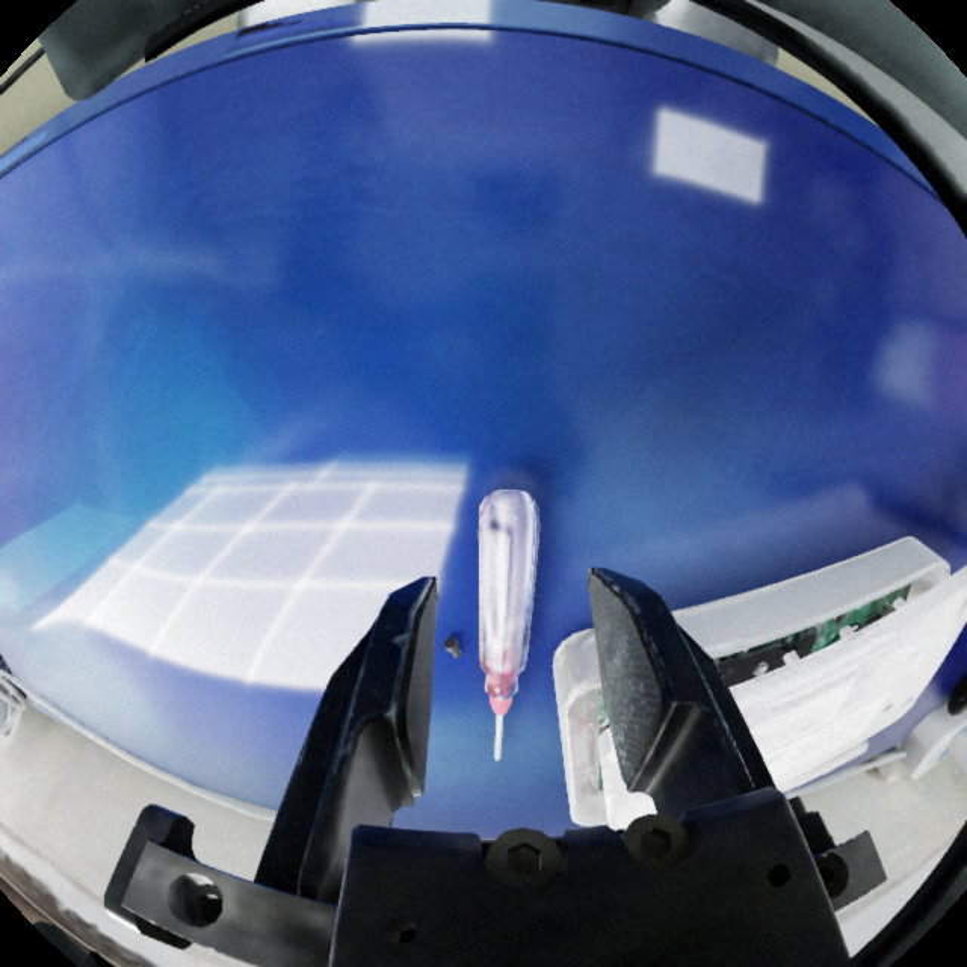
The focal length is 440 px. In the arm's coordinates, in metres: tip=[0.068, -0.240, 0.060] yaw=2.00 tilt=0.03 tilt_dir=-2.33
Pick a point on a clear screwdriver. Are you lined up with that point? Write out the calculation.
Clear screwdriver: pixel (502, 641)
Spot straight below the gripper: (509, 557)
Gap right in the image ≈ -0.001 m
Gap up in the image ≈ -0.030 m
Image right, in the arm's axes = (cos(yaw), sin(yaw)) = (cos(2.00), sin(2.00)) = (-0.416, 0.909)
Image up, in the arm's axes = (-sin(yaw), cos(yaw)) = (-0.909, -0.416)
Move = gap right * image right + gap up * image up = -0.001 * (-0.416, 0.909) + (-0.030) * (-0.909, -0.416) = (0.028, 0.012) m
New position = tip + move = (0.068, -0.240) + (0.028, 0.012) = (0.096, -0.228) m
Length of the move = sqrt(0.028^2 + 0.012^2) = 0.030 m
Lined up (within 0.02 m)? 0.030 >= 0.02, so no
